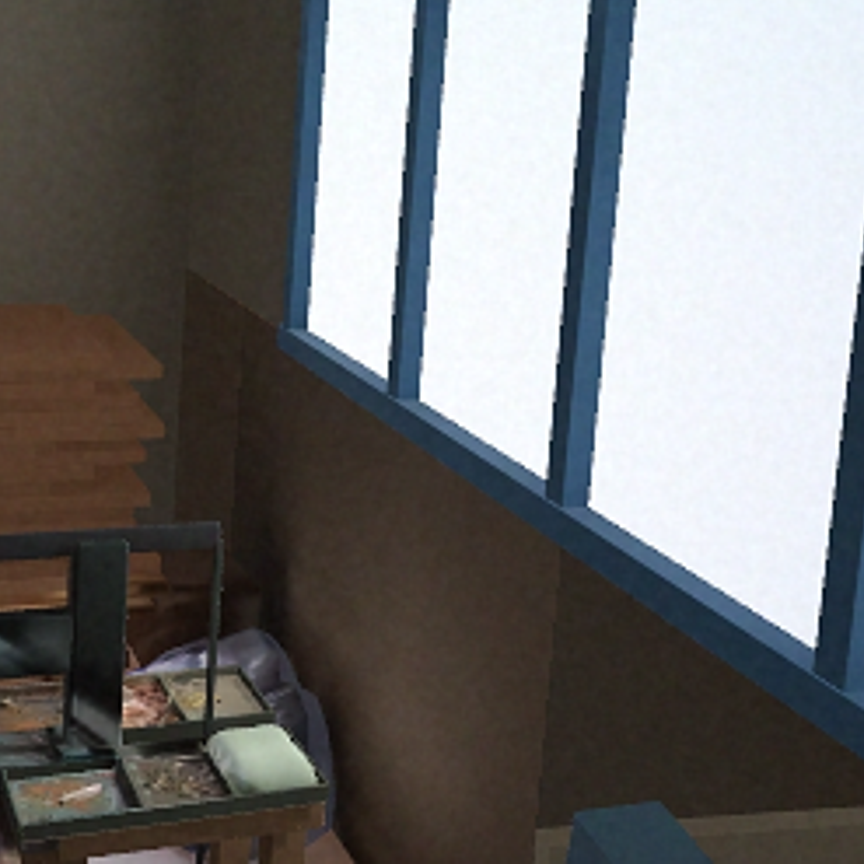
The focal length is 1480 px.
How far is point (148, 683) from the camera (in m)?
2.00
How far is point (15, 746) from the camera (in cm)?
178.0
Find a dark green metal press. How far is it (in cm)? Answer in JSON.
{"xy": [96, 694], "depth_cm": 177.1}
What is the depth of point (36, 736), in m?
1.81
